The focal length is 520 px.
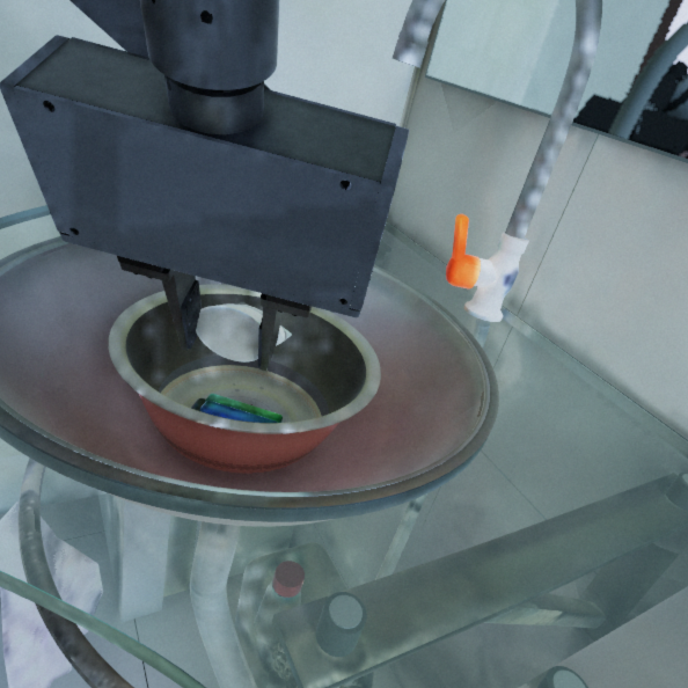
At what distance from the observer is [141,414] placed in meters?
0.465

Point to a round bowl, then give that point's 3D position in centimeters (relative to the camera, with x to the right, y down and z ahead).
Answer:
(320, 348), at (-2.4, 0.4, 53.9)

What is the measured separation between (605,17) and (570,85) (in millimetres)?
88

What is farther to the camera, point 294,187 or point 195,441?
point 195,441

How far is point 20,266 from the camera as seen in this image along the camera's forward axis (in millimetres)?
429

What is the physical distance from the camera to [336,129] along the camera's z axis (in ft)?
0.716

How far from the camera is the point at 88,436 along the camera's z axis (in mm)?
391

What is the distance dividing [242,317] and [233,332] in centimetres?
1.2

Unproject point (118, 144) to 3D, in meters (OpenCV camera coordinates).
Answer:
(-0.090, -0.080, 0.213)

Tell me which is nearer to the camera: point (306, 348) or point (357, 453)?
point (357, 453)

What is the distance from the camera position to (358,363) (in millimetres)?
492

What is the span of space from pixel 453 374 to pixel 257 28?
1.175 ft

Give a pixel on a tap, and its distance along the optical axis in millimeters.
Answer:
(511, 250), 509 millimeters

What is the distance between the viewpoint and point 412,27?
350 mm

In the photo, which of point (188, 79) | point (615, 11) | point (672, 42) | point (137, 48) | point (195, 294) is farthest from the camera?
point (615, 11)

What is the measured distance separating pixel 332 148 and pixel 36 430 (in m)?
0.212

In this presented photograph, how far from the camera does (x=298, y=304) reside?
0.274 m

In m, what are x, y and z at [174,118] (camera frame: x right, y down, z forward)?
(-0.066, -0.088, 0.206)

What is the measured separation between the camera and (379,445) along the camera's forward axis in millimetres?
462
